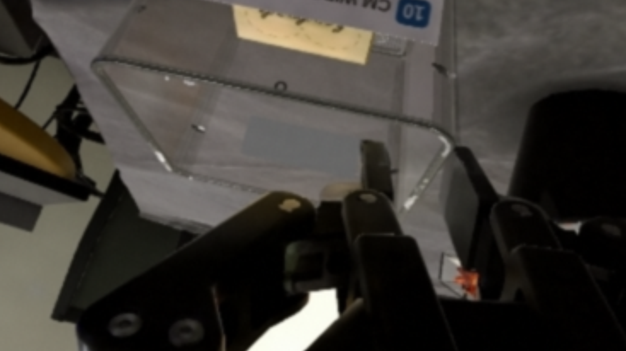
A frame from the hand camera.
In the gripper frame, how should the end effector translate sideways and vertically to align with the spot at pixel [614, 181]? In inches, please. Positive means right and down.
3.4, 0.7
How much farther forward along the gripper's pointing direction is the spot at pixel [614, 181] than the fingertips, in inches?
1.4
